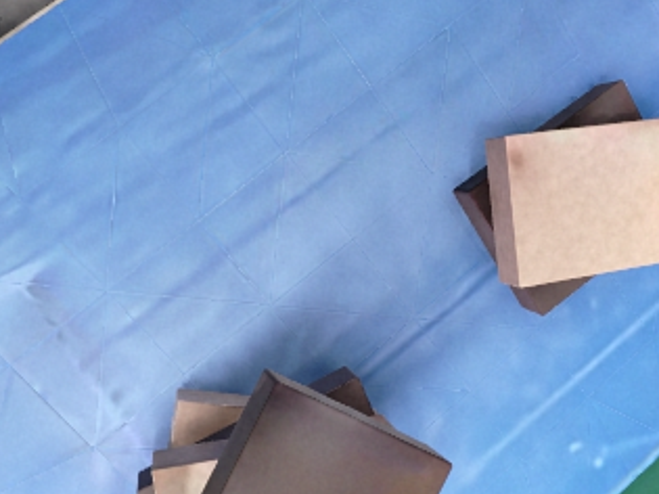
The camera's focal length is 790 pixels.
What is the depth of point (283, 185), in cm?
36.0
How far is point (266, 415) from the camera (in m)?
0.27
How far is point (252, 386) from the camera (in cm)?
37.0
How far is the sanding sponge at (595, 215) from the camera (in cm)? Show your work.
True size ~ 6.7 cm
Edges: (586, 125), (602, 271)
Size in pixels = sqrt((602 - 586)**2 + (271 - 125)**2) = 147 px
Depth = focal length * true size / size in pixels = 790 * 6.7 / 147 = 36.0 cm
